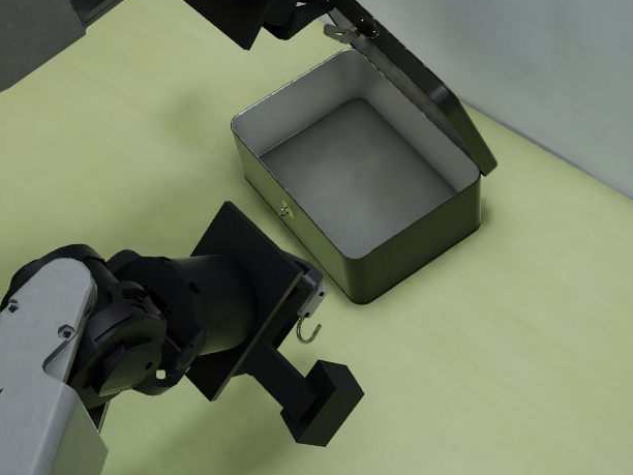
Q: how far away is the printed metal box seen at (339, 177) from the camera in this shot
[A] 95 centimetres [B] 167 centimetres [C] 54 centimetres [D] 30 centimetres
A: [A] 95 centimetres
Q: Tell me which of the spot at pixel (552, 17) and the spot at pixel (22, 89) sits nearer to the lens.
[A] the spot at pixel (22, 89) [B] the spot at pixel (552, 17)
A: [B] the spot at pixel (552, 17)
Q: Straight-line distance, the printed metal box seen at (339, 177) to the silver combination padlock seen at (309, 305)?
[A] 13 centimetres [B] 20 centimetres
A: [B] 20 centimetres
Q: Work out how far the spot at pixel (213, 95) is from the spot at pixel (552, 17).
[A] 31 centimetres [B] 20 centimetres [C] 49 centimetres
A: [A] 31 centimetres
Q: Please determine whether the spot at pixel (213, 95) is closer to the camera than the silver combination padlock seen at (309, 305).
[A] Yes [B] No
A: [B] No
